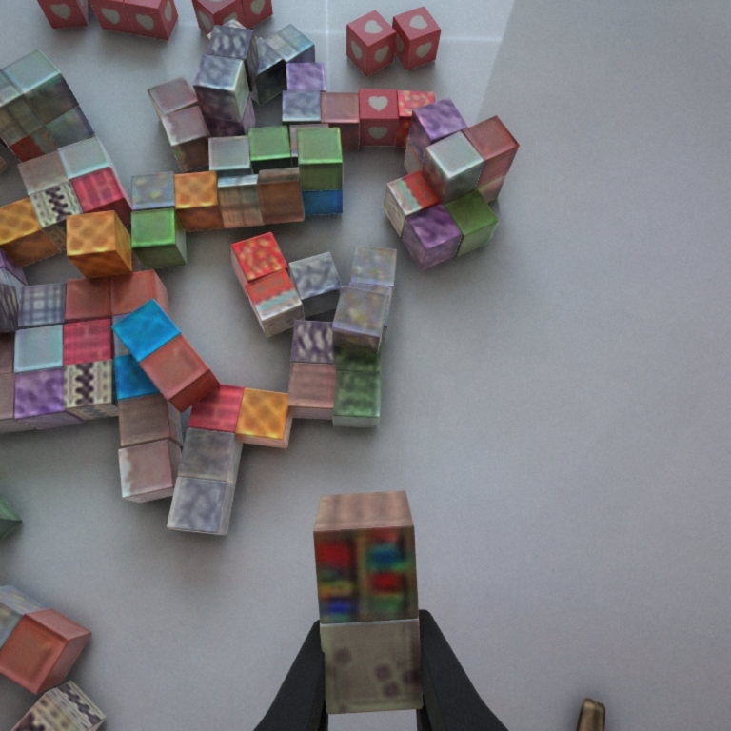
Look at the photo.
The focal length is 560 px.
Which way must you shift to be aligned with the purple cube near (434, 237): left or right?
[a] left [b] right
[b]
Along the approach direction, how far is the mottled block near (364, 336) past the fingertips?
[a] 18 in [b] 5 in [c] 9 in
[b]
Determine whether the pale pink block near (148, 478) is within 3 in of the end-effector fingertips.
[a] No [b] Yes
[a]
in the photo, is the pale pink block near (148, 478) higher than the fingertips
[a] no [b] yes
[b]
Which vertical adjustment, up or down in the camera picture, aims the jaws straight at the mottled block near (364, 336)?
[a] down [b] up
[b]
